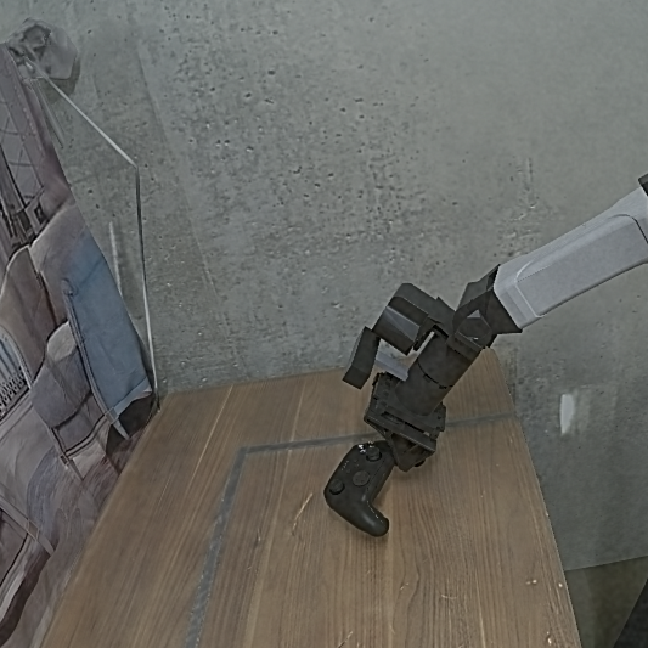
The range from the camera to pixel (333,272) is 93.2 centimetres.
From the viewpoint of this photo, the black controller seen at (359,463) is 63.8 centimetres away.
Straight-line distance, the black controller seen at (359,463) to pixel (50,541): 48.3 centimetres.
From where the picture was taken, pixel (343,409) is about 89.5 centimetres away.
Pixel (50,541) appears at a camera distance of 61.2 centimetres.
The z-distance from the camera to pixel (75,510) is 74.2 centimetres.
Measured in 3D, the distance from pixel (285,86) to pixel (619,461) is 113.3 centimetres.
